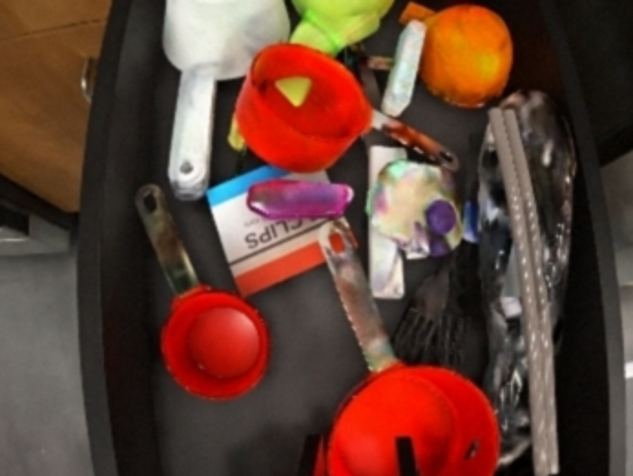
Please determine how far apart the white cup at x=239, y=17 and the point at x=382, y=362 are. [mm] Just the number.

205

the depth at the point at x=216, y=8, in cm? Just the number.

22.7

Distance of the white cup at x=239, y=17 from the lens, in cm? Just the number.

23.6

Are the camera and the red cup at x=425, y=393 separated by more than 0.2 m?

Yes

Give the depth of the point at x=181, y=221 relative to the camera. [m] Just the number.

0.271

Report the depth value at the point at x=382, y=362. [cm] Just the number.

21.3

